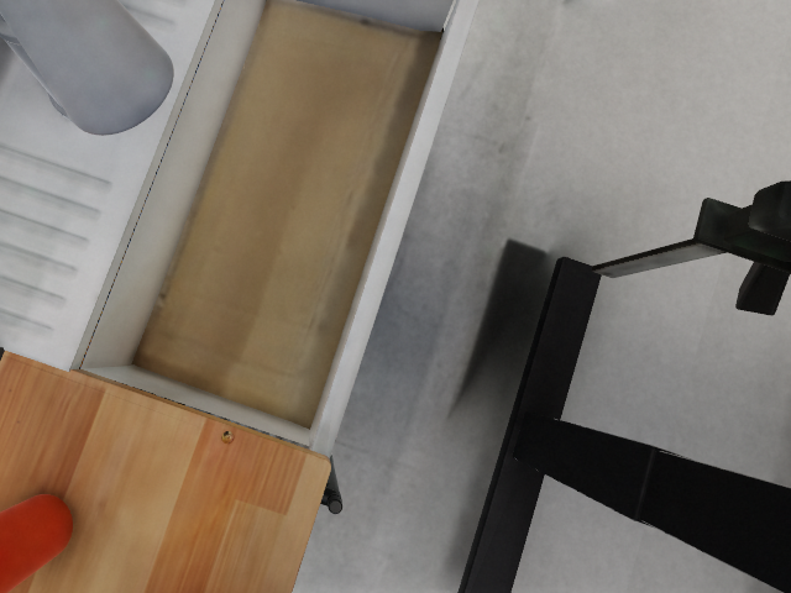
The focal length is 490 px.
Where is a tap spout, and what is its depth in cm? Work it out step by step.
Location: (94, 85)
Edge pixels: (42, 76), (129, 13)
Size in the image = √((129 - 42)² + (76 - 13)²) = 107 px
Real size ≈ 3.2 cm
Distance from the camera = focal length · real size / size in the image = 490 · 3.2 / 107 = 14.7 cm
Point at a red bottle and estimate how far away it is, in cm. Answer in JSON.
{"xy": [0, 555], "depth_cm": 20.5}
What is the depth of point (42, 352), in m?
0.28
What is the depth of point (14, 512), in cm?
23.5
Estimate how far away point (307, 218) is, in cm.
37.7
